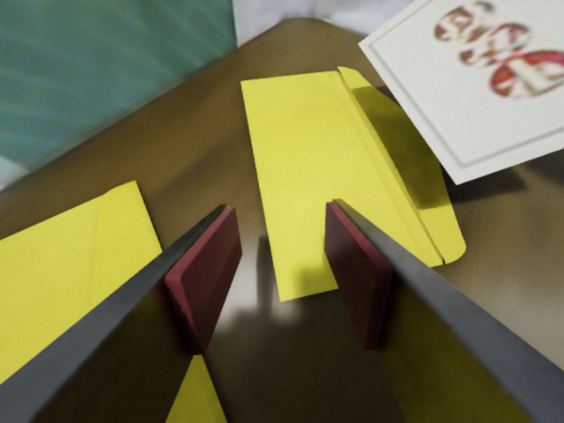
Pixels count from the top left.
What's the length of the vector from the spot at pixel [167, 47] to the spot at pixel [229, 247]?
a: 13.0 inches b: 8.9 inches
b
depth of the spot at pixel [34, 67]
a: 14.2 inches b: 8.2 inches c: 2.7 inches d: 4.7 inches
d
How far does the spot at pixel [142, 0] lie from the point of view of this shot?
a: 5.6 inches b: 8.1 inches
a
